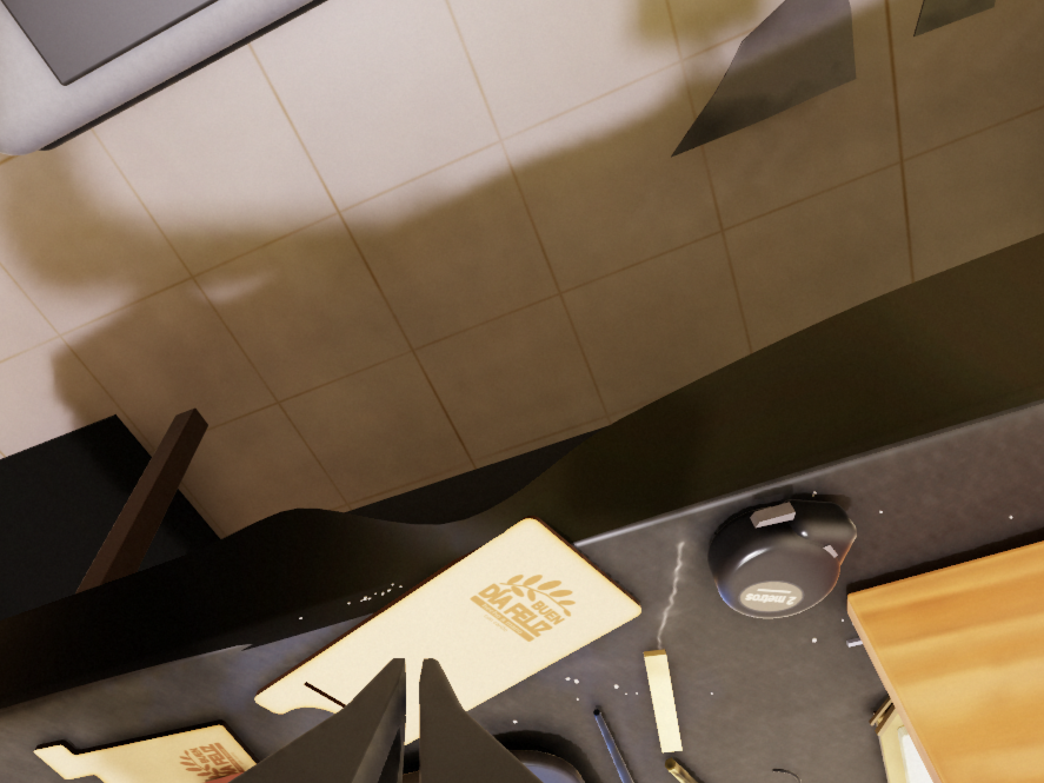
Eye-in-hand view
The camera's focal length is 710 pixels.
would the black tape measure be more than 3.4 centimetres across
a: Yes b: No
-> a
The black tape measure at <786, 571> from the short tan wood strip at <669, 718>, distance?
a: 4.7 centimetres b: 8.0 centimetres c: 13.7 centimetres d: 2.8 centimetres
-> c
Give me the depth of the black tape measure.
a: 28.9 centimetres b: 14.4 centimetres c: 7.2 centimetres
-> a
